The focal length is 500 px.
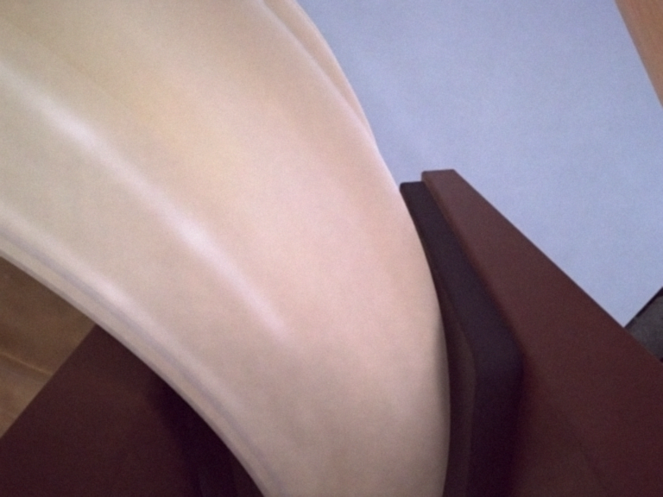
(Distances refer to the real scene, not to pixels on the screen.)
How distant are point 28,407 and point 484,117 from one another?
0.714 ft

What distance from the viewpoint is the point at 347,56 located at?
0.194 metres

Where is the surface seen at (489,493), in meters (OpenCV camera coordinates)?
(0.012, 0.018, 0.036)

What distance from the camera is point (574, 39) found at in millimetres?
225

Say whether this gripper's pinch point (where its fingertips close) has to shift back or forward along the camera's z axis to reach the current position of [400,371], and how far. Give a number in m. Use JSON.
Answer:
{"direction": "back", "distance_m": 0.038}

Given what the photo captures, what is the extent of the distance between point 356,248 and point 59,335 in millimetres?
126

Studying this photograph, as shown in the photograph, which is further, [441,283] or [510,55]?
[510,55]

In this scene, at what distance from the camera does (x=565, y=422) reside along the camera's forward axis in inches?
1.02

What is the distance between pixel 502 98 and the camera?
21.9cm

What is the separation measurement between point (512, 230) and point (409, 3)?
7.11 inches

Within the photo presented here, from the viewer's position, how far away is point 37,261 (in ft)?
0.065

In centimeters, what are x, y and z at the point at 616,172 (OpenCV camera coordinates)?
(14.2, -3.8, 24.7)

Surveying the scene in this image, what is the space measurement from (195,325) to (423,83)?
0.202 meters

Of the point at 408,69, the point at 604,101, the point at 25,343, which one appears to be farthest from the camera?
the point at 604,101

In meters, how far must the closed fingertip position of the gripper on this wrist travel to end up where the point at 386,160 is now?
0.146

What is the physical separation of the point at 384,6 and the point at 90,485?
0.670 ft

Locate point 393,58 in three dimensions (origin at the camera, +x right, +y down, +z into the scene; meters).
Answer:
(0.025, -0.076, 0.200)

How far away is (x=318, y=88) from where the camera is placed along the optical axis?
0.099 feet

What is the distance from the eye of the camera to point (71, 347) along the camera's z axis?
0.129 metres

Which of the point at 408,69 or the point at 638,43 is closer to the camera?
the point at 408,69

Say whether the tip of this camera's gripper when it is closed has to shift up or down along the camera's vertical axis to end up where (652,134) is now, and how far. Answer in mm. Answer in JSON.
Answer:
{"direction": "up", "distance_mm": 61}

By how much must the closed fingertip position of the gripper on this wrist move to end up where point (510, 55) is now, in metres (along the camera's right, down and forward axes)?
(0.077, -0.087, 0.148)

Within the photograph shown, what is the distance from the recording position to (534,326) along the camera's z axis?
0.033 m

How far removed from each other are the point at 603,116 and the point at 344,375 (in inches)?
10.16

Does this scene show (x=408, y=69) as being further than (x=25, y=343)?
Yes

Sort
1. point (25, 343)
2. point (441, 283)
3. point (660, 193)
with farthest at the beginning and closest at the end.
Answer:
1. point (660, 193)
2. point (25, 343)
3. point (441, 283)

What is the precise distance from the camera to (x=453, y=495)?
41 millimetres
